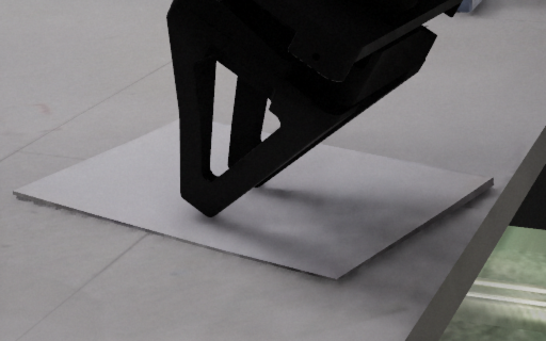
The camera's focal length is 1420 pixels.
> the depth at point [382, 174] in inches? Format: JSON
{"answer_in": 21.3}
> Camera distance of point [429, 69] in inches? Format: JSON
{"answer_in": 27.6}
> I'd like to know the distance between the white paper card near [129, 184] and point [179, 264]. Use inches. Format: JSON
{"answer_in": 3.0}
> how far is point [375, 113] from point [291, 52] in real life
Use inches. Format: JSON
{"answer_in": 8.1}
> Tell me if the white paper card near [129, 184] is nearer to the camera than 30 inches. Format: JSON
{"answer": true}
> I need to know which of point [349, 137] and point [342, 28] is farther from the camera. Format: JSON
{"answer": "point [349, 137]"}
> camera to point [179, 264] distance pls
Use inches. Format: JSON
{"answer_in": 18.5}
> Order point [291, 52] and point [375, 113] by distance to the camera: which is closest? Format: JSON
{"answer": "point [291, 52]"}
